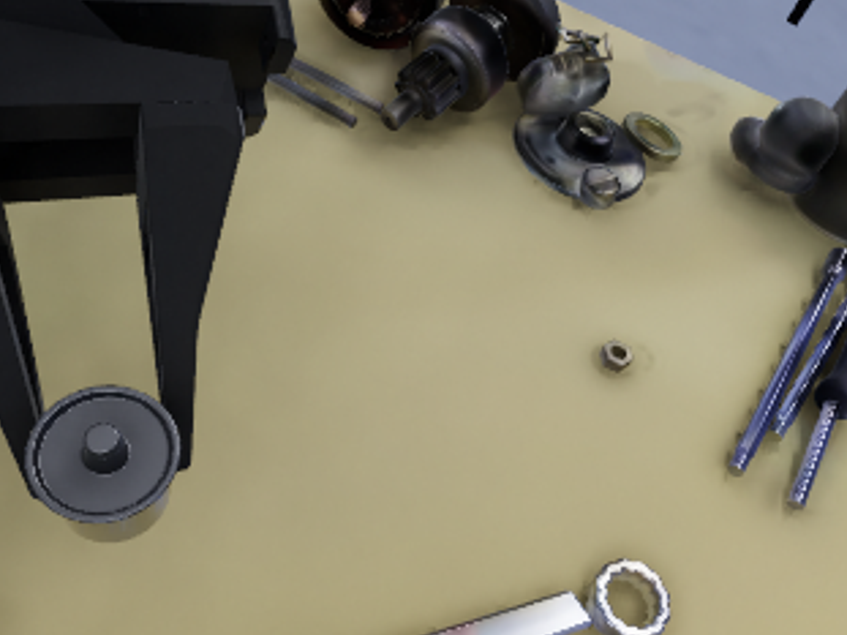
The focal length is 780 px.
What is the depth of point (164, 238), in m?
0.161
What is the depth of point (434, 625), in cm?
24.6
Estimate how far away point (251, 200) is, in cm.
32.8
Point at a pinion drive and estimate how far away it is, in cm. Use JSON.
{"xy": [518, 28], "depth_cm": 39.6}
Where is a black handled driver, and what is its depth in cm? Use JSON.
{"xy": [832, 393], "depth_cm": 33.4}
